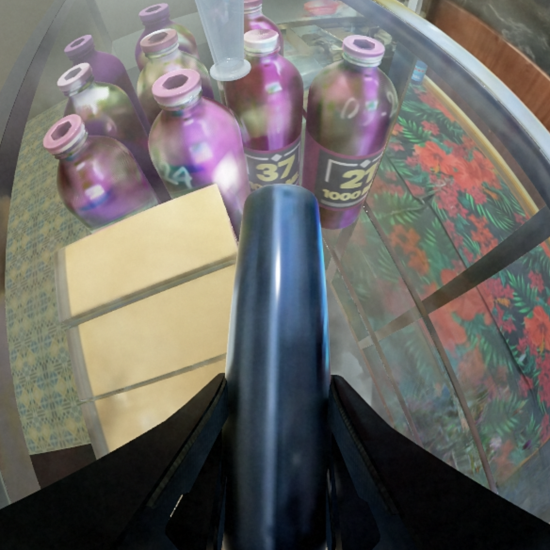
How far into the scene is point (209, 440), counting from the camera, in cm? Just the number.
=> 6.2
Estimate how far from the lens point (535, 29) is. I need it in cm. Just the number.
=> 68.9
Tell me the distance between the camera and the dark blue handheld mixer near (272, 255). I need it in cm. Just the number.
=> 9.3
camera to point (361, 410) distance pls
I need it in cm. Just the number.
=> 6.7
